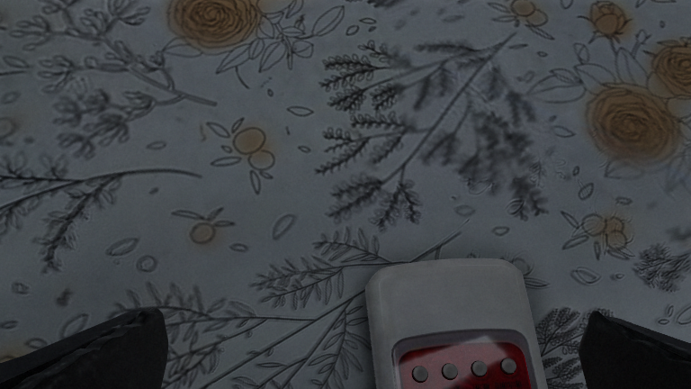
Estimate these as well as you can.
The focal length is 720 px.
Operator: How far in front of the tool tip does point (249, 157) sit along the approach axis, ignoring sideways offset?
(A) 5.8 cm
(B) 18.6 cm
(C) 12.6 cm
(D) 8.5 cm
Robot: C
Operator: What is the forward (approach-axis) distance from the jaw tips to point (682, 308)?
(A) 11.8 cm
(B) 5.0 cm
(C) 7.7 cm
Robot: C
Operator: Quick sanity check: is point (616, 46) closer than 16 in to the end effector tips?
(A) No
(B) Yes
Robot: B
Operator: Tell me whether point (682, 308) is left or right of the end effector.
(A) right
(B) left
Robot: A
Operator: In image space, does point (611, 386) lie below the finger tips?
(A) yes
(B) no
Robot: A
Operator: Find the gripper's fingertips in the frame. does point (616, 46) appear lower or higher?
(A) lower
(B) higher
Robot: B
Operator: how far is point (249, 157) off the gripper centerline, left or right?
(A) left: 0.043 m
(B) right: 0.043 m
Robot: A
